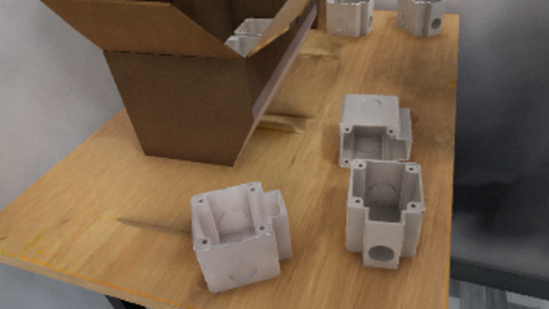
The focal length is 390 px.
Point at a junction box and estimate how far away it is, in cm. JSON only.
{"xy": [382, 190], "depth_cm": 34.1}
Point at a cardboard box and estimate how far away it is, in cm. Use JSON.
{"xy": [204, 96], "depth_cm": 35.6}
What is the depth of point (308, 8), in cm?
51.6
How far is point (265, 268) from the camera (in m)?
0.293
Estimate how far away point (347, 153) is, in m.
0.397
